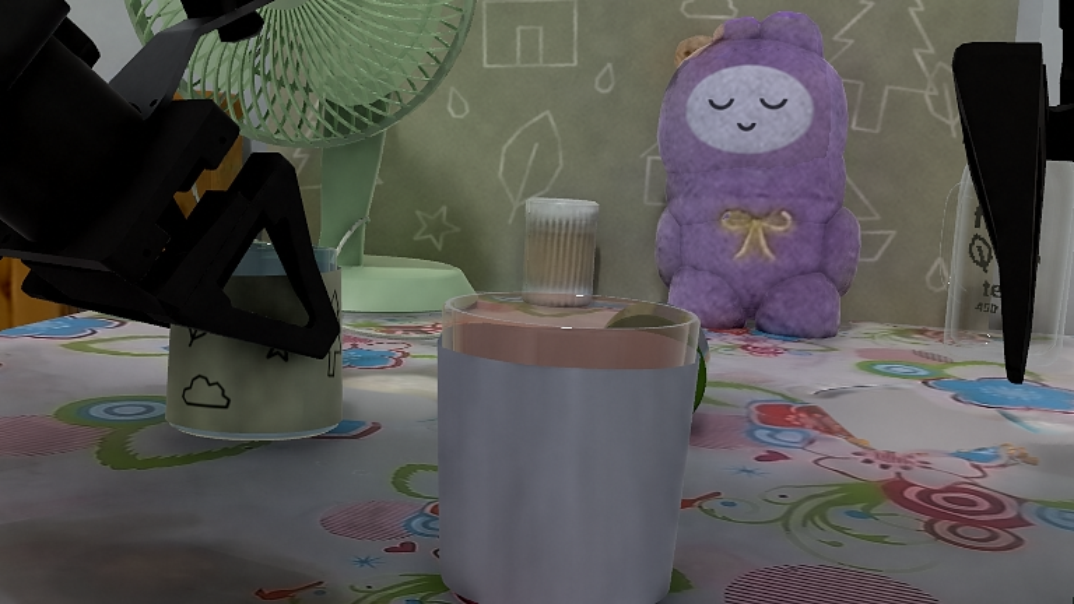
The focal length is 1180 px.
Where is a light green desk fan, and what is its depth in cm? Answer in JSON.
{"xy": [383, 53], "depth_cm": 72.8}
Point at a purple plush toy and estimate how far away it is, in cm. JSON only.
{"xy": [753, 193], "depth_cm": 79.3}
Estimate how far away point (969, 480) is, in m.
0.453
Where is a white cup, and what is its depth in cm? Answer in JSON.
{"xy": [555, 480], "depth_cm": 28.9}
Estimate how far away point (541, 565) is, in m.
0.294
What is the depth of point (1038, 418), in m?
0.575
